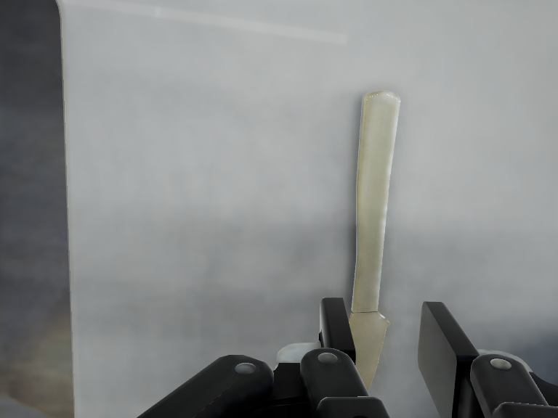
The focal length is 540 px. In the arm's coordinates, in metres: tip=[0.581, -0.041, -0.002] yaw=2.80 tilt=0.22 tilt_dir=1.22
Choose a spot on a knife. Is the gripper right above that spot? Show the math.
Knife: pixel (379, 144)
Going straight down, the gripper lands at: (366, 276)
Error right in the picture ~ -0.001 m
Error up in the picture ~ 0.050 m
Picture right, in the arm's axes = (cos(yaw), sin(yaw)) = (cos(2.80), sin(2.80)) = (-0.942, 0.335)
Picture up, in the arm's axes = (-sin(yaw), cos(yaw)) = (-0.335, -0.942)
Move = error right * picture right + error up * picture up = -0.001 * (-0.942, 0.335) + 0.050 * (-0.335, -0.942) = (-0.016, -0.047) m
Goal = tip + move = (0.581, -0.041) + (-0.016, -0.047) = (0.565, -0.088) m
Distance to move = sqrt((-0.016)**2 + (-0.047)**2) = 0.050 m
Lined up (within 0.02 m)? 0.050 >= 0.02, so no
